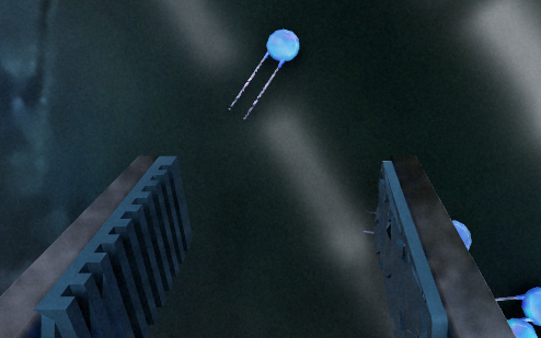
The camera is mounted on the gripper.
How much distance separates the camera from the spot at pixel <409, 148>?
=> 135 millimetres
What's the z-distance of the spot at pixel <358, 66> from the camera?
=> 139 millimetres
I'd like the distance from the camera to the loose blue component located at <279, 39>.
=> 139 millimetres
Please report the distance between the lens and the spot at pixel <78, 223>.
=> 67 millimetres
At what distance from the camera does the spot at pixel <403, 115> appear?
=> 136 millimetres
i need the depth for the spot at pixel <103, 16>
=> 155 millimetres
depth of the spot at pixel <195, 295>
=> 143 millimetres
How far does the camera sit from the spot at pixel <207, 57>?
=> 148 millimetres
